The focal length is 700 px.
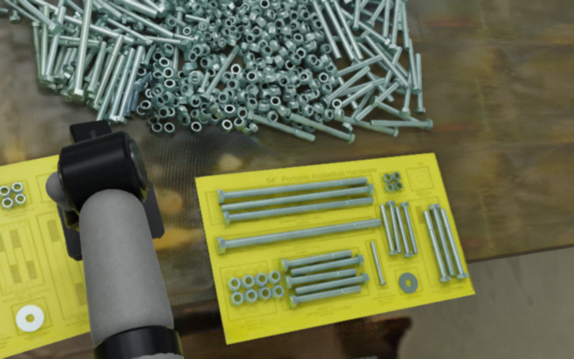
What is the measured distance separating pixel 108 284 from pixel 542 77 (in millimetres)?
938

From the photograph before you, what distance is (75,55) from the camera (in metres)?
0.91

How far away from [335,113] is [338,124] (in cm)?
3.2

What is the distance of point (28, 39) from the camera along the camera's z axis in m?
0.92

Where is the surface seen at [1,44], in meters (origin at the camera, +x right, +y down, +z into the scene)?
(-0.366, -0.173, 0.902)

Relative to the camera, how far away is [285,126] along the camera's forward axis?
99.0 cm

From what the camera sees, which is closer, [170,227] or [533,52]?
[170,227]

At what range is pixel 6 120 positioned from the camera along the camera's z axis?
873 mm

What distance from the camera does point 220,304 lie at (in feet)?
2.91

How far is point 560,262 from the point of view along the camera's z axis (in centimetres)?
201.2

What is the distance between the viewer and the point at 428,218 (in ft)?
3.37

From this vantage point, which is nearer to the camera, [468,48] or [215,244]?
[215,244]

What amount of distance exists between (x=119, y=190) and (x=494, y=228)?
2.246 ft

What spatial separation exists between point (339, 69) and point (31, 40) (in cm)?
44.2

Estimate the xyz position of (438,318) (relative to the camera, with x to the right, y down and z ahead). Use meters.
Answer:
(0.391, 0.360, 1.815)

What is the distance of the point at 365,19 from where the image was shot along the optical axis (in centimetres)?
112.2

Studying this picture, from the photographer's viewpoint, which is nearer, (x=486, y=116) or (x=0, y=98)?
(x=0, y=98)
